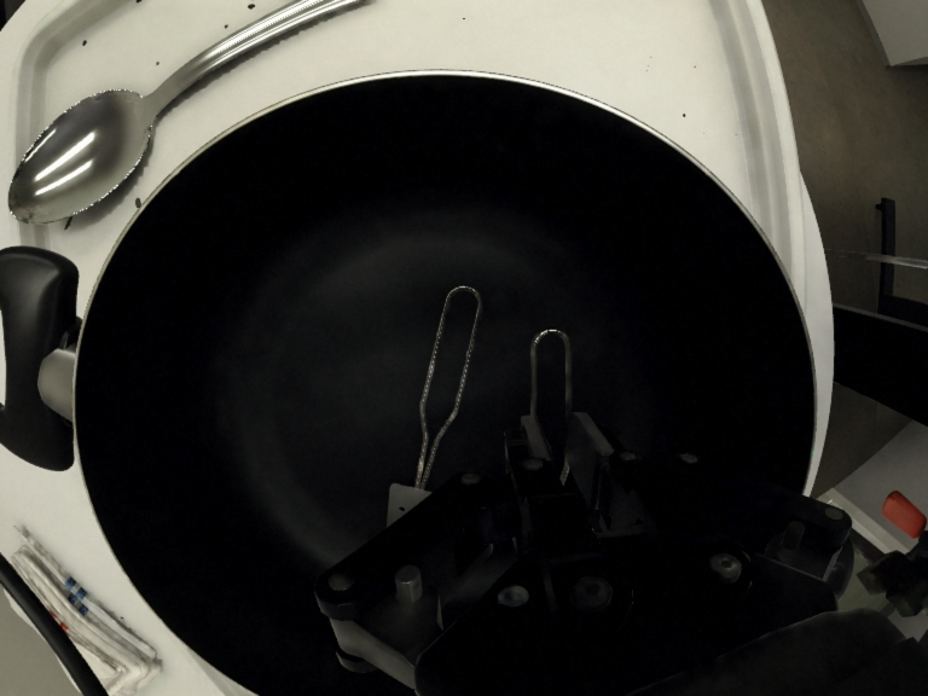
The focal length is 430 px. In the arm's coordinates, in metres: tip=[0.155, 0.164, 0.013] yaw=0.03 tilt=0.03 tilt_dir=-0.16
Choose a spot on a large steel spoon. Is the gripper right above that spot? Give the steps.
Large steel spoon: pixel (103, 129)
Where the gripper would land: (532, 400)
Error right in the picture ≈ -0.229 m
Error up in the picture ≈ 0.163 m
Picture right, in the arm's axes = (cos(yaw), sin(yaw)) = (cos(0.03), sin(0.03)) = (1.000, 0.030)
Picture up, in the arm's axes = (-sin(yaw), cos(yaw)) = (-0.030, 1.000)
Move = error right * picture right + error up * picture up = -0.229 * (1.000, 0.030) + 0.163 * (-0.030, 1.000) = (-0.234, 0.156) m
New position = tip + move = (0.155, 0.164) + (-0.234, 0.156) = (-0.079, 0.320) m
Length of the move = sqrt((-0.234)^2 + 0.156^2) = 0.281 m
Lined up (within 0.02 m)? 0.281 >= 0.02, so no
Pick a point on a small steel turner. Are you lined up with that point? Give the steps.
Small steel turner: pixel (415, 497)
Where the gripper would land: (532, 400)
Error right in the picture ≈ -0.061 m
Error up in the picture ≈ -0.049 m
Picture right, in the arm's axes = (cos(yaw), sin(yaw)) = (cos(0.03), sin(0.03)) = (1.000, 0.030)
Picture up, in the arm's axes = (-sin(yaw), cos(yaw)) = (-0.030, 1.000)
Move = error right * picture right + error up * picture up = -0.061 * (1.000, 0.030) + (-0.049) * (-0.030, 1.000) = (-0.060, -0.051) m
New position = tip + move = (0.155, 0.164) + (-0.060, -0.051) = (0.095, 0.113) m
Length of the move = sqrt((-0.060)^2 + (-0.051)^2) = 0.079 m
Lined up (within 0.02 m)? 0.079 >= 0.02, so no
